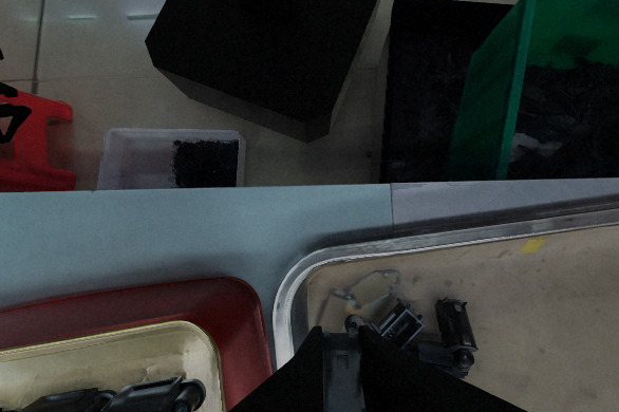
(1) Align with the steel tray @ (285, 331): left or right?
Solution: Aligning the TCP with the steel tray @ (285, 331) requires a shift to the left.
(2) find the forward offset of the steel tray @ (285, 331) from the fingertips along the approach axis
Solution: Measured along the approach axis, the fingertips are short of the steel tray @ (285, 331) by 0.054 metres.
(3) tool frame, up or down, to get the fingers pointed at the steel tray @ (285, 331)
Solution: For pointing at the steel tray @ (285, 331), the required vertical shift in the gripper's frame is down.
